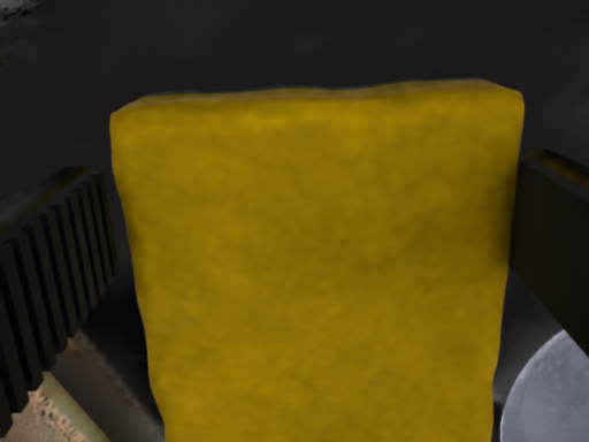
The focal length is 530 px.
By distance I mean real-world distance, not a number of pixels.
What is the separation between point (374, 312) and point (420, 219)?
0.02m

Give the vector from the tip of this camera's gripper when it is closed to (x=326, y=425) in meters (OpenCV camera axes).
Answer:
(0.004, 0.049, 0.000)

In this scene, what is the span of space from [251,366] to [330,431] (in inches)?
0.91

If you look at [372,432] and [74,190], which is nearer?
[74,190]

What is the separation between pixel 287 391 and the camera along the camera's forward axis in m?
0.11

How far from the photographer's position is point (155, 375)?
107mm

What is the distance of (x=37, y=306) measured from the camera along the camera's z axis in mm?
71

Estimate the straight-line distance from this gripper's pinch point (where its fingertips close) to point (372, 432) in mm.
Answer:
52

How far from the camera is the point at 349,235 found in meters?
0.10

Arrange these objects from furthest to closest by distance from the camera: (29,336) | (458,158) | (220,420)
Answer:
(220,420) > (458,158) > (29,336)

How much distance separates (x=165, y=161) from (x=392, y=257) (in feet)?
0.14

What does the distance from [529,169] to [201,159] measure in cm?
5.5

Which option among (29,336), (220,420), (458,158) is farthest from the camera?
(220,420)

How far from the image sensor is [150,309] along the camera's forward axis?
0.10m

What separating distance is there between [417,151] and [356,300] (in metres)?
0.03

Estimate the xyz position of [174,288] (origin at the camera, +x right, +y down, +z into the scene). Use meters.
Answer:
(-0.023, 0.013, 0.100)

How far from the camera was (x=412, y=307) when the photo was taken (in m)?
0.10

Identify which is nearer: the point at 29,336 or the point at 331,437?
the point at 29,336

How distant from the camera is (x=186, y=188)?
0.09 meters

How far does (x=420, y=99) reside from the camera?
0.290ft

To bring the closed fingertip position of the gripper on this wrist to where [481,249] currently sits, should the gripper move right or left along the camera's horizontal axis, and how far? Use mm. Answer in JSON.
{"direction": "right", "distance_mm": 32}

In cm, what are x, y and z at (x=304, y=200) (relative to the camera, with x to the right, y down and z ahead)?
(0.2, -0.4, 9.4)

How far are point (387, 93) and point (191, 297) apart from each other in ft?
0.17

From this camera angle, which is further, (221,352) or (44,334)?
(221,352)

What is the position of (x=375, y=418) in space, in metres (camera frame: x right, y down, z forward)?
(0.017, 0.041, 0.112)

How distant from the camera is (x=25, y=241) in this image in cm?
6.9
